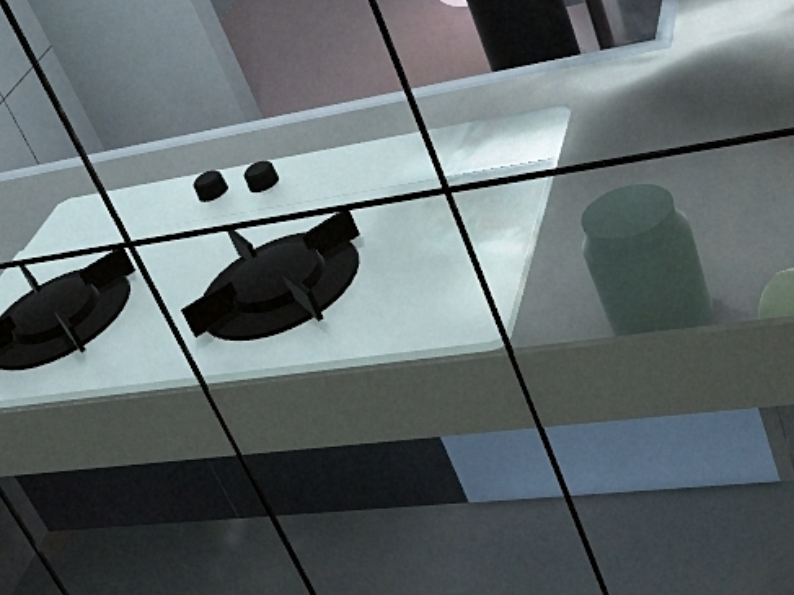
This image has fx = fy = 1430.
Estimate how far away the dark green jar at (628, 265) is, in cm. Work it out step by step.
Physical span ≈ 8.9 cm
Edges: (591, 277), (695, 246)
Span in the image = sqrt((695 - 591)^2 + (277 - 246)^2) = 109 px
Distance = focal length * physical span / span in the image = 1430 * 8.9 / 109 = 116.8 cm
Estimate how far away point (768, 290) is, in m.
1.193
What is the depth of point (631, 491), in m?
2.044
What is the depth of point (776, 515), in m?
1.907
